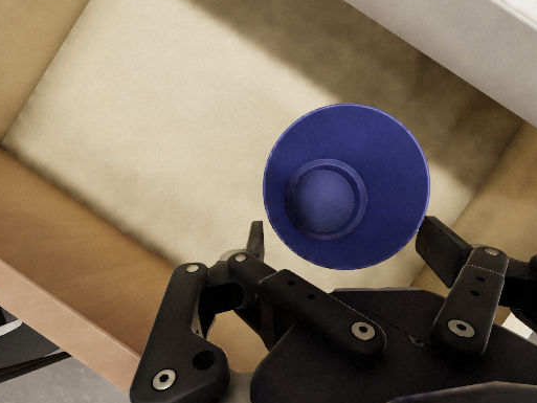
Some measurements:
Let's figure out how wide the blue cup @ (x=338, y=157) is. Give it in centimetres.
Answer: 7.9 cm
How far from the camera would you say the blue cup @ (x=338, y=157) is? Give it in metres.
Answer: 0.185 m
